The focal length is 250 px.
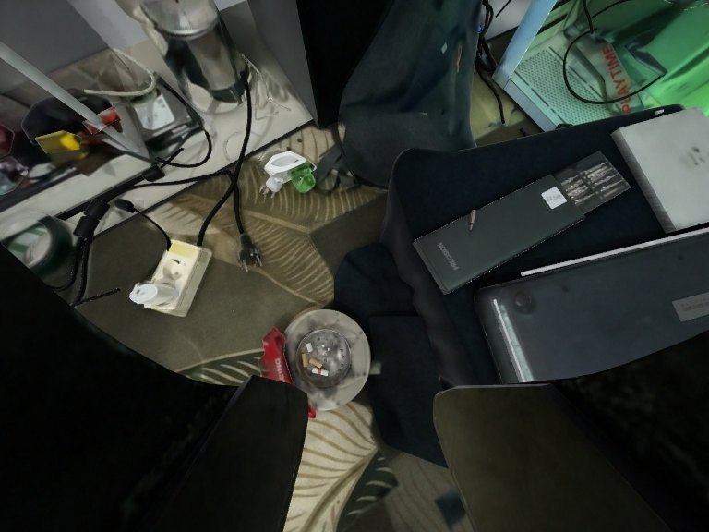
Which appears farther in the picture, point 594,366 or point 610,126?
point 610,126

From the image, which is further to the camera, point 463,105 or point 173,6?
point 463,105

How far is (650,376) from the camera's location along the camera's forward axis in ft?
0.084

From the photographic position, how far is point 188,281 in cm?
40.9

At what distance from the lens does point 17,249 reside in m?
0.437

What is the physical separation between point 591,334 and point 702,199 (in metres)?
0.205

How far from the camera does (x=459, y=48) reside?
0.439 m

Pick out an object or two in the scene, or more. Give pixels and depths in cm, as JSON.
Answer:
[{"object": "white charger", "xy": [158, 296], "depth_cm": 36.4}, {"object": "black power plug", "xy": [250, 253], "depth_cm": 41.6}, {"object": "dark grey screwdriver case", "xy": [548, 198], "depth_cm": 24.7}, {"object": "round ashtray", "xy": [322, 392], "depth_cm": 36.0}]

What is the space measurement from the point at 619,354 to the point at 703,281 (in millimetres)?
106

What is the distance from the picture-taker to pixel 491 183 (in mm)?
266

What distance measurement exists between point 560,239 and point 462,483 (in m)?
0.274

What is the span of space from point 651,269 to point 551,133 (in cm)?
16.9

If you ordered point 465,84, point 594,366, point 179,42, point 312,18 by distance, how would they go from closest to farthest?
point 594,366
point 312,18
point 179,42
point 465,84

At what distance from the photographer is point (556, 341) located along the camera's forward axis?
0.206 metres

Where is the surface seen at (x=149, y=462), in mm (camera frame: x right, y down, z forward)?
(-21, 20, 26)

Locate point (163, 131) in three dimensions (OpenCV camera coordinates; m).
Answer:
(-0.354, -0.250, 0.462)

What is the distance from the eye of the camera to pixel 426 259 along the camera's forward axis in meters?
0.236

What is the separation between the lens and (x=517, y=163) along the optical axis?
272mm
